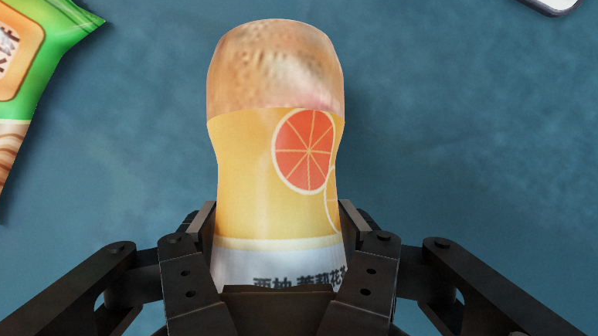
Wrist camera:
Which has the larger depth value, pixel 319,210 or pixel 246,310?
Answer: Of pixel 319,210 and pixel 246,310, the one sitting further away is pixel 319,210.
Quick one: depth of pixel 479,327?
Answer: By my estimate, pixel 479,327 is 84 mm from the camera.
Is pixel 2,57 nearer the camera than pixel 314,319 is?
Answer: No.
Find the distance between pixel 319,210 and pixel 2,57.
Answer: Pixel 319,210 and pixel 2,57 sit about 229 mm from each other.
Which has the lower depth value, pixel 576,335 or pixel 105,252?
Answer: For pixel 576,335 versus pixel 105,252, closer to the camera is pixel 576,335.
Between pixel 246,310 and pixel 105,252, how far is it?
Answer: Between pixel 105,252 and pixel 246,310, the distance is 56 mm.
